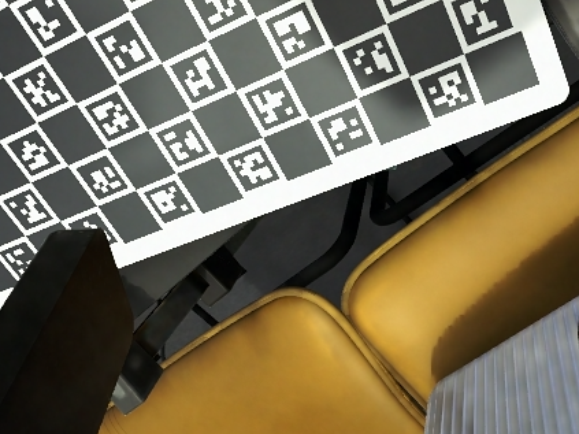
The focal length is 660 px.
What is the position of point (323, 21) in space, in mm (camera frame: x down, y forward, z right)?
(-66, 221, 12)

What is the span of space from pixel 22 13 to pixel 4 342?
20.0 cm

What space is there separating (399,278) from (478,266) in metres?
0.045

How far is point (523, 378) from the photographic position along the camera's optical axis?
315mm

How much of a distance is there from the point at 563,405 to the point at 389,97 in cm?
15.8

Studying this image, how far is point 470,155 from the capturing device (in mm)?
436

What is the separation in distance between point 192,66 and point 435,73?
87 mm

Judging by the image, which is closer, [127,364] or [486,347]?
[127,364]

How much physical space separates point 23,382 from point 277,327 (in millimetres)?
335

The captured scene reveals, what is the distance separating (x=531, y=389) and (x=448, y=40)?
0.579 feet

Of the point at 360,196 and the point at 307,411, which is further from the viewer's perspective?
the point at 360,196

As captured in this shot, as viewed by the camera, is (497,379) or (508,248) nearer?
(497,379)

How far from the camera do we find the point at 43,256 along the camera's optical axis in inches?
3.34

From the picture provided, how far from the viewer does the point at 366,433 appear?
41.2 centimetres

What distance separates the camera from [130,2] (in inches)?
9.14

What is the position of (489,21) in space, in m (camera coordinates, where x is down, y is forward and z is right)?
(-0.064, 0.210, 0.065)

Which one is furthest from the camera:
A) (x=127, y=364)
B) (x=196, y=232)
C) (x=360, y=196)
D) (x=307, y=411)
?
(x=360, y=196)

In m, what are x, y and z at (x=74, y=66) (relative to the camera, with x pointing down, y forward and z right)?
(-0.055, 0.249, -0.078)

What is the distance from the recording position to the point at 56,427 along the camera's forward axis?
3.05 inches

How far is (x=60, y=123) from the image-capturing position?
10.34 inches

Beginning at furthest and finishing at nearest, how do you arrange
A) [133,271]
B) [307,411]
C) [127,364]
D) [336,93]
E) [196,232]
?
1. [307,411]
2. [133,271]
3. [127,364]
4. [196,232]
5. [336,93]

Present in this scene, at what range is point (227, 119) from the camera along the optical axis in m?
0.247

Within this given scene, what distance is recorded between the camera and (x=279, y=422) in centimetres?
44.9
